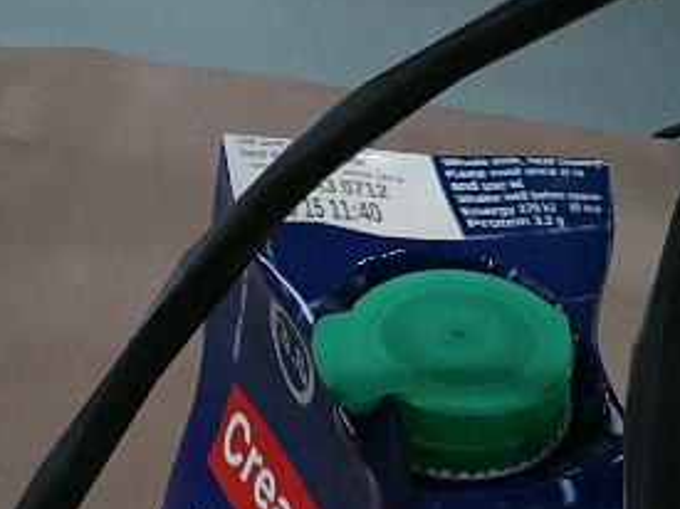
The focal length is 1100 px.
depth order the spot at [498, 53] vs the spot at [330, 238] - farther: The spot at [330, 238]
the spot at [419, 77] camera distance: 0.11 metres
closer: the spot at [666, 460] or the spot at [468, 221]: The spot at [666, 460]
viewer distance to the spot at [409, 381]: 0.14 metres
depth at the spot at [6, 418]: 0.42 metres
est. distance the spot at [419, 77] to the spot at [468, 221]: 0.07 metres
